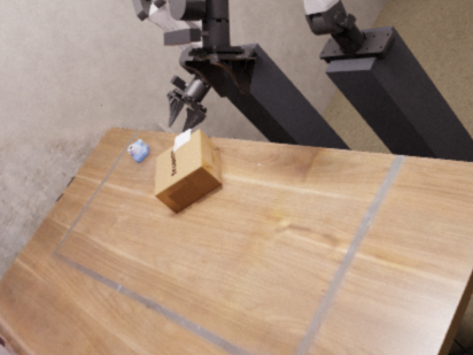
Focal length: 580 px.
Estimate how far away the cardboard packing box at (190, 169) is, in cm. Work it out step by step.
Real size ≈ 20.6 cm
Edges: (155, 193), (219, 151)
Size in the image = sqrt((219 - 155)^2 + (193 - 151)^2) = 77 px
Depth = focal length * real size / size in the image = 580 * 20.6 / 77 = 155.2 cm
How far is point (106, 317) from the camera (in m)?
1.42
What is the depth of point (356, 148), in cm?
250.9
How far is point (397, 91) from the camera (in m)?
1.43
